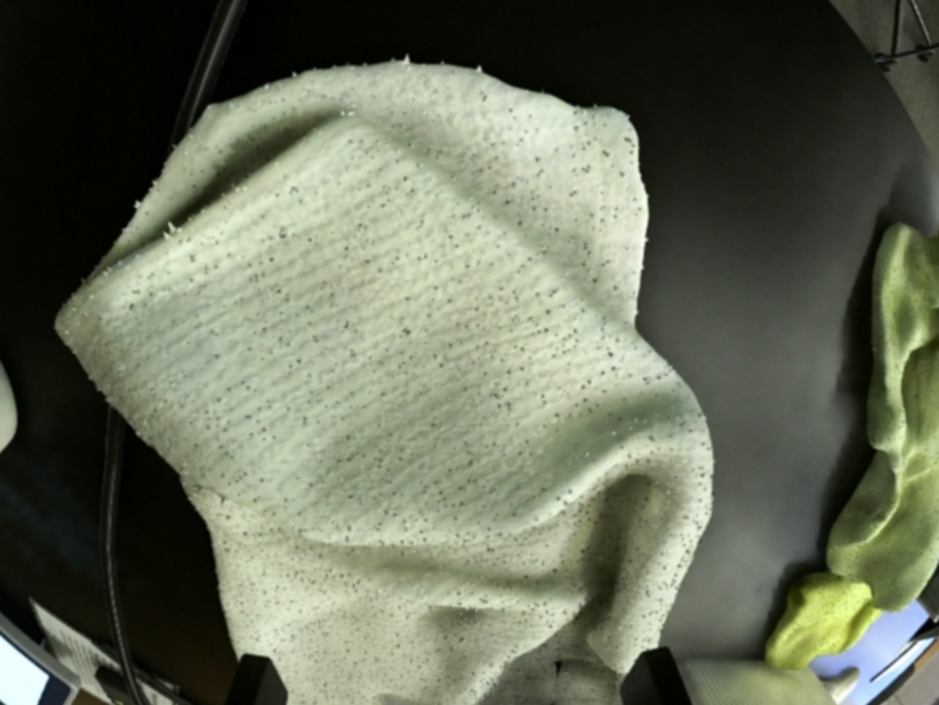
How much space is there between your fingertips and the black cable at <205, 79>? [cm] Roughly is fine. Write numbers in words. sixteen centimetres
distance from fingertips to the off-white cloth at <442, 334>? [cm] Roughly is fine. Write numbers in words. eight centimetres
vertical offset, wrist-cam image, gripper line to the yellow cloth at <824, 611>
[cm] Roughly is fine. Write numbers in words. down by thirteen centimetres
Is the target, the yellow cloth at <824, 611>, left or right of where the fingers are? right
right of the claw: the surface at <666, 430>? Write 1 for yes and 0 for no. 1
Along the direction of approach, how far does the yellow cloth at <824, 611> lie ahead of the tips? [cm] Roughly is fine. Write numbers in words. four centimetres
